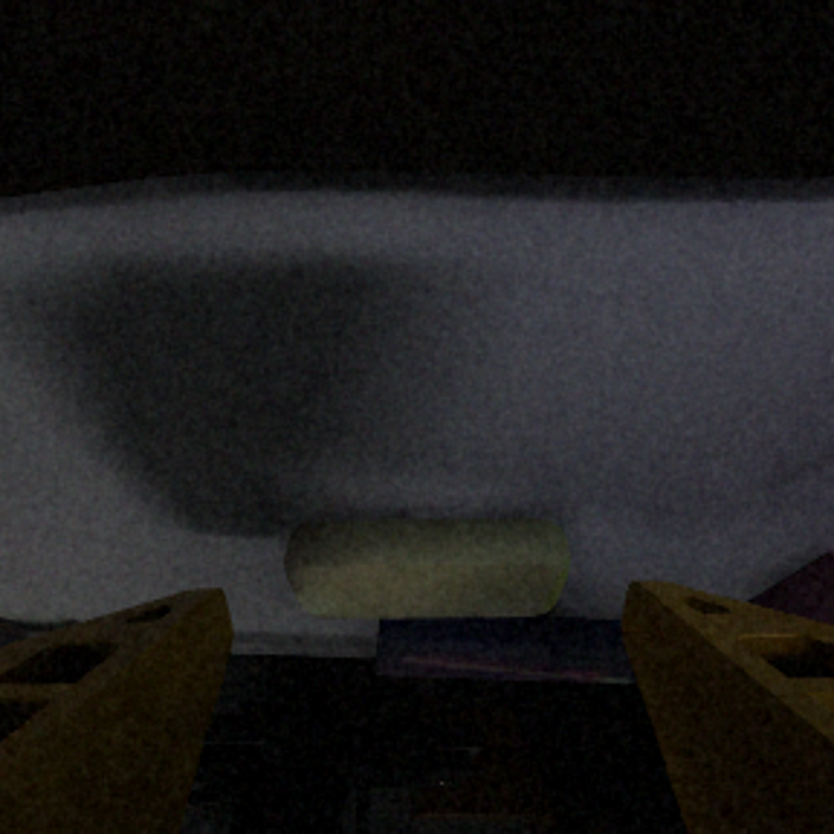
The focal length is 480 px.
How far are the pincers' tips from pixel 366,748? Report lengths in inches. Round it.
9 inches
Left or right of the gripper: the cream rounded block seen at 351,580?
left
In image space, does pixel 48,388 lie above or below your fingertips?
above
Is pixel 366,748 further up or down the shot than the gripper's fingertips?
down
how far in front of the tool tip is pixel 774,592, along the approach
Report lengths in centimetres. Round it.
3 centimetres
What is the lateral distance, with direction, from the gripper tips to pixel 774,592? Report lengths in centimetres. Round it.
9 centimetres right
